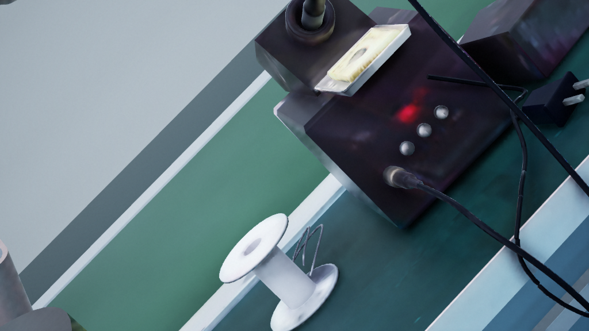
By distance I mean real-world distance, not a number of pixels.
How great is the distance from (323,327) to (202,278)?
0.986ft

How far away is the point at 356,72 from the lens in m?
0.788

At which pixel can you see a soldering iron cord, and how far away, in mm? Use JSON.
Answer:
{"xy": [418, 6], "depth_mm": 701}

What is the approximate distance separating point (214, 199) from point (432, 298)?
1.902ft

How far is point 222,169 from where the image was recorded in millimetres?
1341

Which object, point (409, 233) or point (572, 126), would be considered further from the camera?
point (409, 233)

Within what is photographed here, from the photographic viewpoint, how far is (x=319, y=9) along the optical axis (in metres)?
0.798

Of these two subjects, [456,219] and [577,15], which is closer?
[456,219]

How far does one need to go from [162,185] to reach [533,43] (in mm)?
760

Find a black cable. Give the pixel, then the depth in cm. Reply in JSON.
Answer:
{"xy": [524, 149], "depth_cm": 75.6}

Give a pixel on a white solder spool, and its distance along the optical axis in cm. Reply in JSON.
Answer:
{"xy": [264, 258], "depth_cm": 81.4}

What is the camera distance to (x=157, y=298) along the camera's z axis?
114.1cm

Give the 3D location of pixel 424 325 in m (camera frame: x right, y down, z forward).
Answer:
(0.081, 0.101, 0.698)

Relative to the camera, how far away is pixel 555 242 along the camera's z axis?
2.322 feet

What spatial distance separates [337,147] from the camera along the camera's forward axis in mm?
812

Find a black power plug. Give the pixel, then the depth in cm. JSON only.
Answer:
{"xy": [542, 103], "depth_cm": 76.7}

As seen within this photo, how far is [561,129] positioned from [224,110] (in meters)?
0.880

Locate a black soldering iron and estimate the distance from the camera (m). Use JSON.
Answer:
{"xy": [317, 7], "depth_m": 0.792}

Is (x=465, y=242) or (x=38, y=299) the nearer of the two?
(x=465, y=242)

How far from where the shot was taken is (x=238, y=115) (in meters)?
1.495

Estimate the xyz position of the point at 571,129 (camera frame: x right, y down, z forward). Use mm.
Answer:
(188, -24, 753)

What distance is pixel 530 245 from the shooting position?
0.703m
